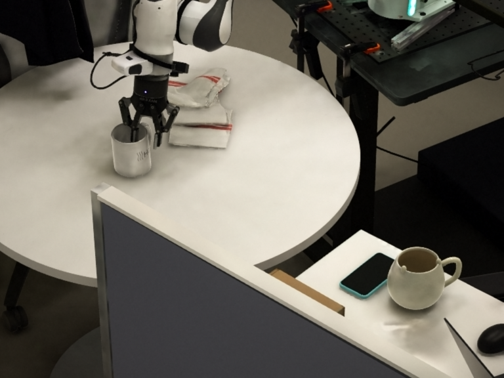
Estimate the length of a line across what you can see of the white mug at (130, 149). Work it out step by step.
Physical span ≈ 8.1 cm
Endpoints: (112, 151), (149, 148)
Span in pixels = √((149 - 112)² + (151 - 148)²) = 37 px
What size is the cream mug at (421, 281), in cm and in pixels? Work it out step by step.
Physical span ≈ 12.5 cm
Endpoints: (413, 309), (431, 250)
Span in pixels = √((431 - 413)² + (309 - 250)²) = 62 px
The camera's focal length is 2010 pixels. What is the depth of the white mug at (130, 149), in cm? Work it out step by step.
Depth = focal length · physical span / span in pixels = 2010 · 8.1 / 37 = 440.0 cm
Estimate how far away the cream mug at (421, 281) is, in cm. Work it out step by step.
Depth = focal length · physical span / span in pixels = 2010 · 12.5 / 62 = 405.2 cm
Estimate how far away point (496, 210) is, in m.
5.200
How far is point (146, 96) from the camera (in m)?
4.345
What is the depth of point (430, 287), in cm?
404.0
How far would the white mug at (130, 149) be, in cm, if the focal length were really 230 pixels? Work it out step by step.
Depth = focal length · physical span / span in pixels = 230 · 8.1 / 37 = 50.4 cm
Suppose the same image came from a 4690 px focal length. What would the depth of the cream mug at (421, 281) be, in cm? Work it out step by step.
Depth = focal length · physical span / span in pixels = 4690 · 12.5 / 62 = 945.6 cm
